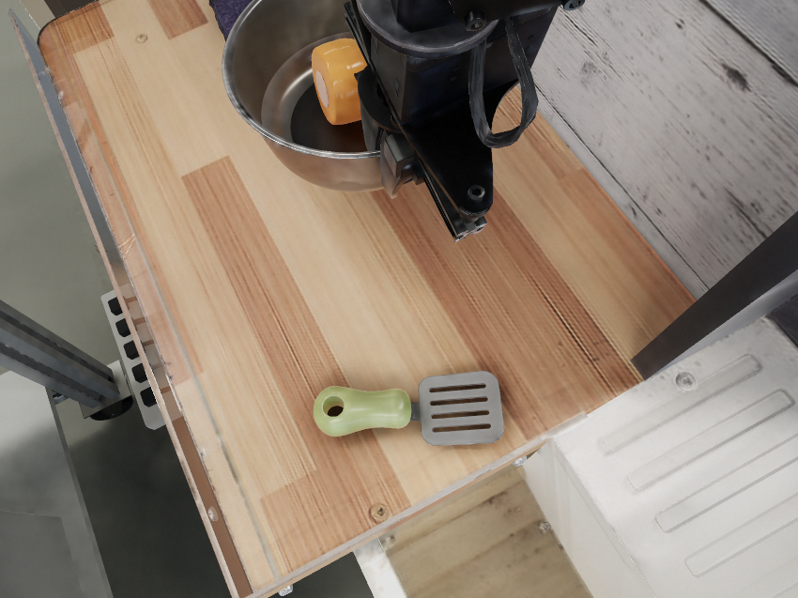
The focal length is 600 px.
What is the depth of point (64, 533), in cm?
60.1
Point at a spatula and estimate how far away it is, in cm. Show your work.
Position in the image: (368, 403)
Edge pixels: (316, 424), (501, 405)
Span in pixels = √((501 − 316)² + (424 − 405)²) = 186 px
Real span ≈ 8.4 cm
Depth = focal length × real span ÷ span in pixels = 600 × 8.4 ÷ 186 = 27.1 cm
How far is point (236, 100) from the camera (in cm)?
25.6
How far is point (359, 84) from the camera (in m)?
0.209
